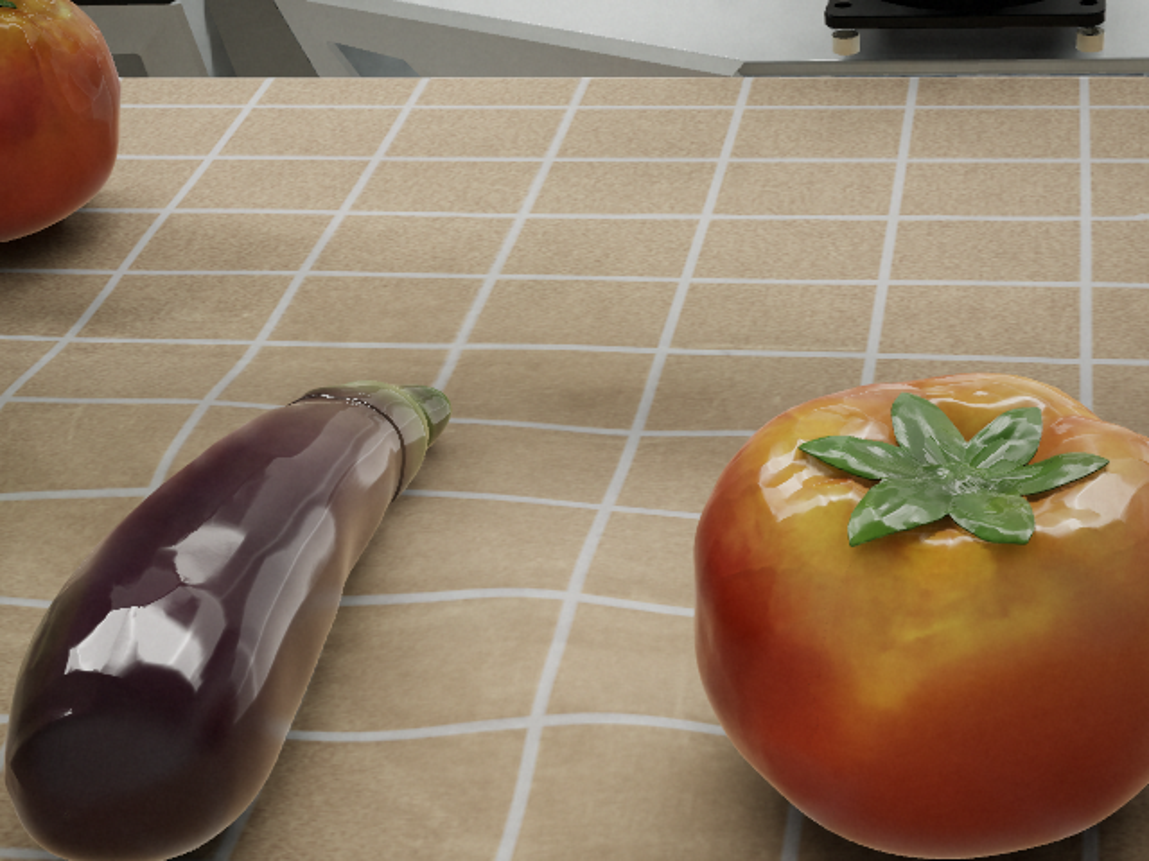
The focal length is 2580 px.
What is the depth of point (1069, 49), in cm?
75.1
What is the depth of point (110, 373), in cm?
58.9
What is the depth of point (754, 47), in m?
0.77
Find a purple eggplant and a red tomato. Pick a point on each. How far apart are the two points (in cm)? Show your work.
Purple eggplant: at (106, 713), depth ~ 40.1 cm
Red tomato: at (981, 650), depth ~ 37.8 cm
Difference in the image plane ~ 13.3 cm
Depth difference = 40.1 - 37.8 = 2.3 cm
Total distance = sqrt(difference in the image plane**2 + depth difference**2) = sqrt(13.3**2 + 2.3**2) = 13.5 cm
